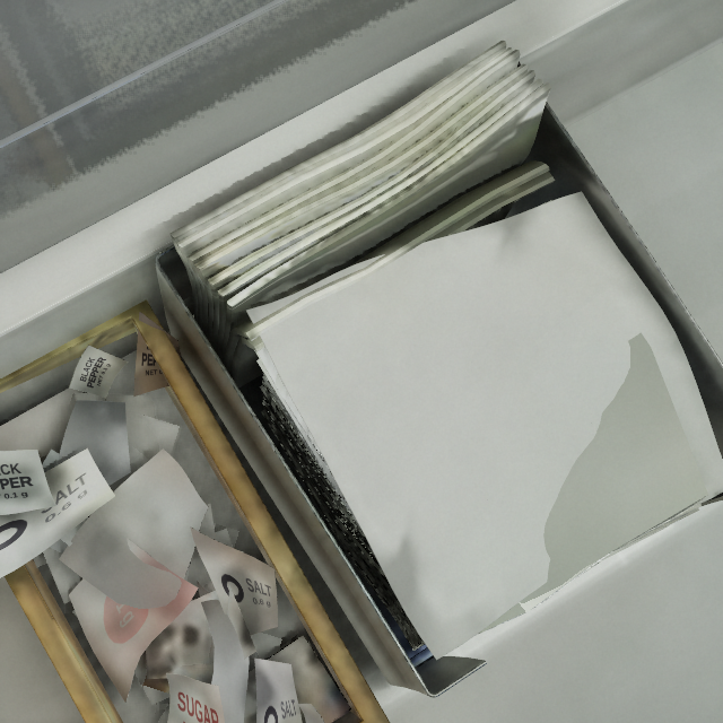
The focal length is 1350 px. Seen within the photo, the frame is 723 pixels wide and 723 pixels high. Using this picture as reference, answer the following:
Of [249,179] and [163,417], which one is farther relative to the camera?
[163,417]

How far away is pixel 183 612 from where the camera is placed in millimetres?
474

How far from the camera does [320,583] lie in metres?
0.528

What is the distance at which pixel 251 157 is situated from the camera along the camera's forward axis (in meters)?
0.456

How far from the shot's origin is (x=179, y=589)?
47.2cm

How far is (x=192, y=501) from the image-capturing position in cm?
47.6

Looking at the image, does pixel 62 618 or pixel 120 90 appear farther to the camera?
pixel 62 618

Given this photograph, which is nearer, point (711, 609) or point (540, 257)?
point (540, 257)

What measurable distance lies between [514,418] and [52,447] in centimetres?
17.5

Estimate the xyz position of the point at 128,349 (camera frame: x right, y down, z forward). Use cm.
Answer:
(-8.9, -0.5, 51.6)

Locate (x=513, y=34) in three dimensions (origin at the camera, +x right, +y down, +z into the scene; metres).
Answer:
(0.053, -0.114, 0.472)

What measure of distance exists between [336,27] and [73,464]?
6.99 inches

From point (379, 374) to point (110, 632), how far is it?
0.132m

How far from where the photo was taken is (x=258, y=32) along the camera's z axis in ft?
1.213

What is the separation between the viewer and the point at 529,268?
0.452 meters

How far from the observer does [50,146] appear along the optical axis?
0.364 m

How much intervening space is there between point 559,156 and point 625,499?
0.394 feet
